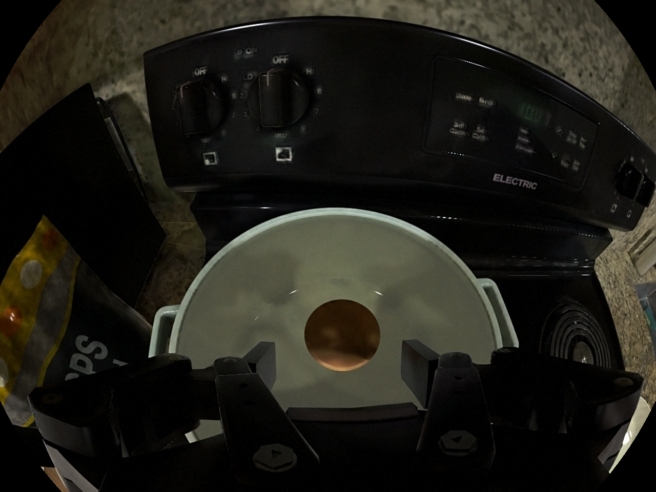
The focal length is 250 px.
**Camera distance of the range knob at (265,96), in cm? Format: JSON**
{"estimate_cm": 15.2}

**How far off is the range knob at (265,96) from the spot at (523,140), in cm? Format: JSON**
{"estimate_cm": 23.5}

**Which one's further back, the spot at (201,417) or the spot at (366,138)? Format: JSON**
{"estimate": "spot at (366,138)"}

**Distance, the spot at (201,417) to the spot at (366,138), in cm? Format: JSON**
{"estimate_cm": 21.3}

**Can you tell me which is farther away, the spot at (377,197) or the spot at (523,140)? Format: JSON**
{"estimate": "spot at (377,197)"}

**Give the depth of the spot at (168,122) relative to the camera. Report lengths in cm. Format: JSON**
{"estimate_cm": 18.7}

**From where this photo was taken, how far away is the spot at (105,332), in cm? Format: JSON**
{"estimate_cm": 18.2}

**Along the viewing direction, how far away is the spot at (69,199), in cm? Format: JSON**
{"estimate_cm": 19.1}

